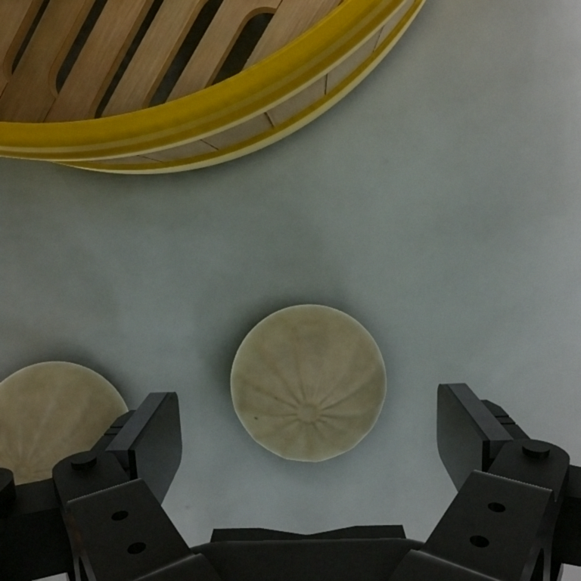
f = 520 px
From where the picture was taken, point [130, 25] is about 15 cm away.
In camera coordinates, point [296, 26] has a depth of 15 cm.
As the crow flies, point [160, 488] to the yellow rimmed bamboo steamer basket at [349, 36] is 11 cm.
